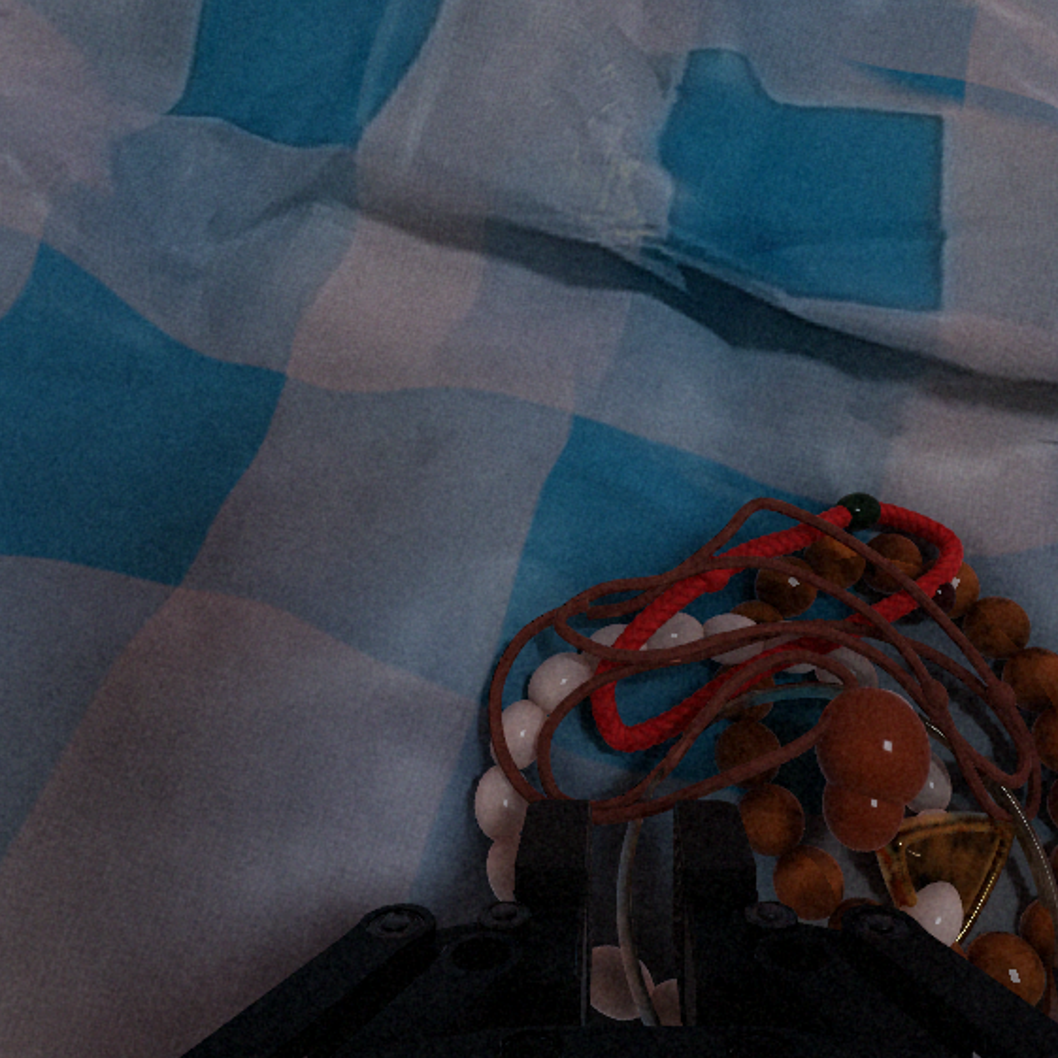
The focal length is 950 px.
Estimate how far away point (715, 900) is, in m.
0.10
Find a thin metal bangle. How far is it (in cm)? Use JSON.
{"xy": [998, 794], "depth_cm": 14.0}
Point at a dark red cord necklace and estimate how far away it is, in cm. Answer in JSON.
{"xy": [881, 749], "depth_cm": 12.2}
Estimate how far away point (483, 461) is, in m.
0.16
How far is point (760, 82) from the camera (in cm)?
19.3
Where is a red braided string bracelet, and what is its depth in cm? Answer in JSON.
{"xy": [938, 581], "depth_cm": 15.3}
